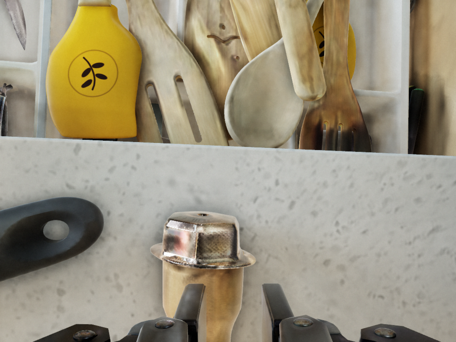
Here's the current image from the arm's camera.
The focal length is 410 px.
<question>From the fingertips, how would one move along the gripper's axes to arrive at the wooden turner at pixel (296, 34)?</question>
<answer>right by 48mm / up by 145mm / forward by 153mm</answer>
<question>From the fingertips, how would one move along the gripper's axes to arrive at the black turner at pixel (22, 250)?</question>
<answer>left by 82mm / up by 19mm / forward by 15mm</answer>
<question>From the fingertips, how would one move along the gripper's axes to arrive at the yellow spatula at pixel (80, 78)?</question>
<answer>left by 102mm / up by 111mm / forward by 137mm</answer>
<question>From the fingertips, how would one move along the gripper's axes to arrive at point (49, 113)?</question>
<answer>left by 132mm / up by 89mm / forward by 155mm</answer>
